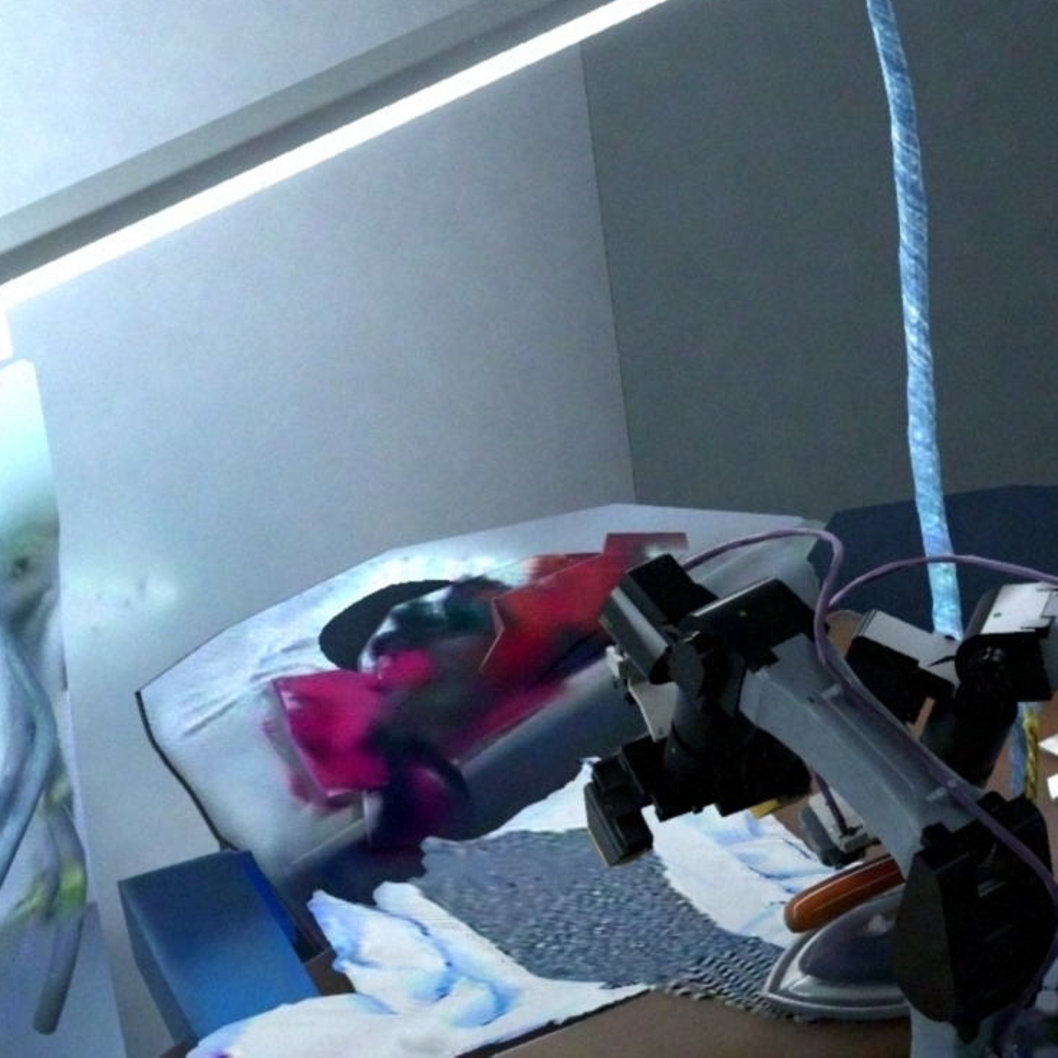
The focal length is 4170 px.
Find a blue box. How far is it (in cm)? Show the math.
Location: (224, 907)
Edge pixels: (140, 971), (285, 911)
Span in pixels = √((285 − 140)² + (971 − 911)²) = 157 px
True span ≈ 13.1 cm
Distance = focal length × true span ÷ span in pixels = 4170 × 13.1 ÷ 157 = 347.9 cm
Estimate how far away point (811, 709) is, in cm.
265.9
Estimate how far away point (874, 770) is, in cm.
262.6
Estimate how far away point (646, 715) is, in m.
2.867
